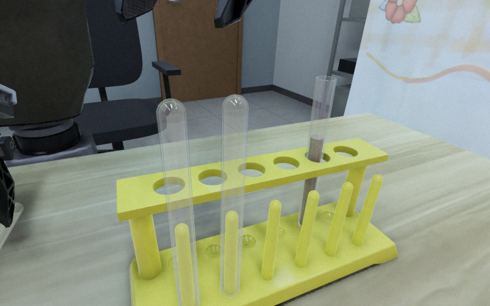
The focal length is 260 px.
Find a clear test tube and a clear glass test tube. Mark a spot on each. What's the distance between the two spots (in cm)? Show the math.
Clear test tube: at (233, 190), depth ≈ 14.8 cm
Clear glass test tube: at (320, 106), depth ≈ 20.0 cm
Gap in the image plane ≈ 8.5 cm
Depth gap = 20.0 - 14.8 = 5.2 cm
Straight-line distance = sqrt(gap in the image plane^2 + depth gap^2) = sqrt(8.5^2 + 5.2^2) = 10.0 cm
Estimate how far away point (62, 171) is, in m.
0.360
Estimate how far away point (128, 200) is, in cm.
16.7
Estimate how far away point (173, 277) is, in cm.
20.8
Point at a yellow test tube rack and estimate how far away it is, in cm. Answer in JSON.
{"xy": [322, 234], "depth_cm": 25.5}
